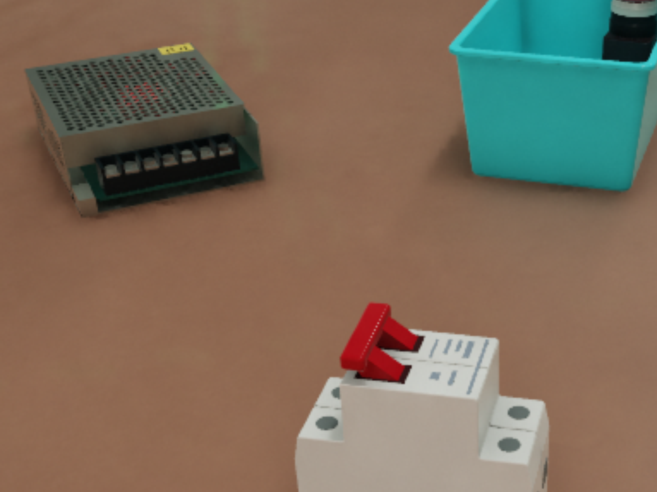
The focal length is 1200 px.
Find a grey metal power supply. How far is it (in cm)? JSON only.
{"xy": [98, 148], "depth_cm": 63.8}
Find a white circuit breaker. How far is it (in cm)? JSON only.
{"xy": [403, 446], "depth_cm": 39.0}
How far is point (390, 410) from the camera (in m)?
0.383
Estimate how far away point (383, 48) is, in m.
0.847
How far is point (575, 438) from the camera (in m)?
0.477
